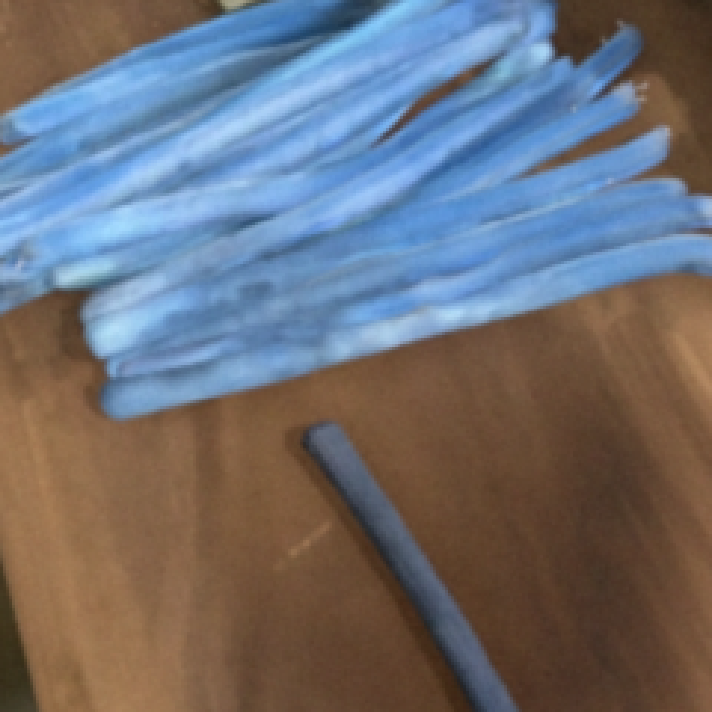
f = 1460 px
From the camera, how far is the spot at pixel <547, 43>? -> Roughly 39.6 cm.
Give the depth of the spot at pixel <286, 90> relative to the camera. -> Roughly 37.1 cm.
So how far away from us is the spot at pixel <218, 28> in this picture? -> Roughly 40.8 cm.
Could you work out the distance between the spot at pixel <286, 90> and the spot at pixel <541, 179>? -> Roughly 6.8 cm.
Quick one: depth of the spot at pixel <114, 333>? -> Roughly 35.0 cm.
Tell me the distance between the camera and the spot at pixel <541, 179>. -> Roughly 37.0 cm.
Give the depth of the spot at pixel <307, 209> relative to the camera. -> Roughly 36.6 cm.
